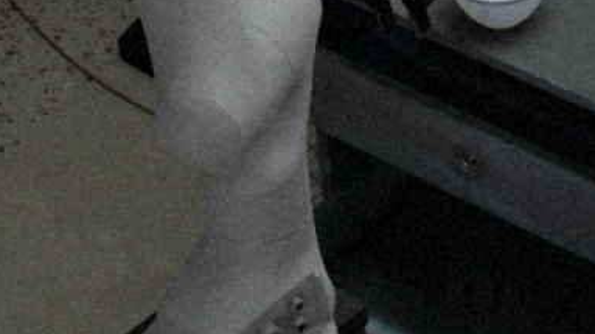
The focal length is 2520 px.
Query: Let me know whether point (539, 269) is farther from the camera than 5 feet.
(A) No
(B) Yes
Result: B
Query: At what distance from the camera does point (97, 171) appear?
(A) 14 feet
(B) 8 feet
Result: A
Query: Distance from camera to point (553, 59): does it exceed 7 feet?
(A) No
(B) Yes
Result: B
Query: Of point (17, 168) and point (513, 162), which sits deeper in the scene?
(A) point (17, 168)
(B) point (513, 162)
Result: A
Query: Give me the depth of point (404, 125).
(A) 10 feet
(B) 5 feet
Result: A
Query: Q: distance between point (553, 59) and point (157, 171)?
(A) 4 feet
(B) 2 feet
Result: A
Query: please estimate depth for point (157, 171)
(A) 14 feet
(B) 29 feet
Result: A
